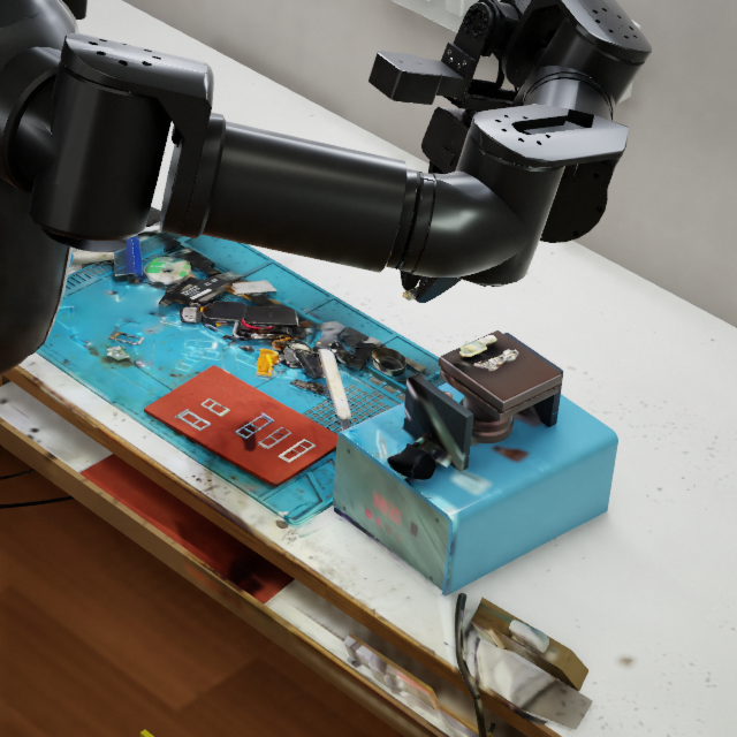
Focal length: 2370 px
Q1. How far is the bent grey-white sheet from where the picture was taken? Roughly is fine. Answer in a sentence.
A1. The distance between the camera and the bent grey-white sheet comes out to 2.0m.

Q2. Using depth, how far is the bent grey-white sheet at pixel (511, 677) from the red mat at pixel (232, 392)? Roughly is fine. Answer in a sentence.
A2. The 3D distance between the bent grey-white sheet at pixel (511, 677) and the red mat at pixel (232, 392) comes to 0.5m.

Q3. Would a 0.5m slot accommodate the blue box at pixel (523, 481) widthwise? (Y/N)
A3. Y

